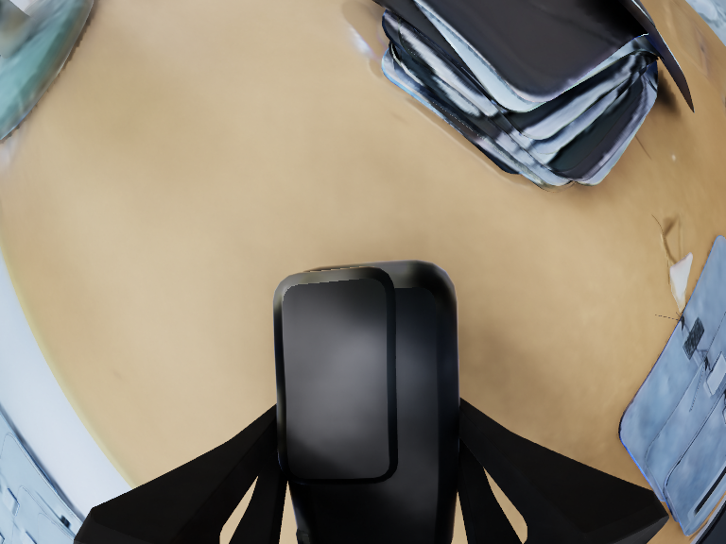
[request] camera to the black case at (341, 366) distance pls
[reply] About 9.0 cm.
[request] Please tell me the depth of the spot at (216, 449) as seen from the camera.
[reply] About 6.8 cm.
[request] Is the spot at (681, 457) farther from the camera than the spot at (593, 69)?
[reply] Yes.
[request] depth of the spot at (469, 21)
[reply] About 13.6 cm.
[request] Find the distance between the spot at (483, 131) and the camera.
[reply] About 16.6 cm.
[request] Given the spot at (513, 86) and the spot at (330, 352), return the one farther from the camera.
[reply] The spot at (513, 86).
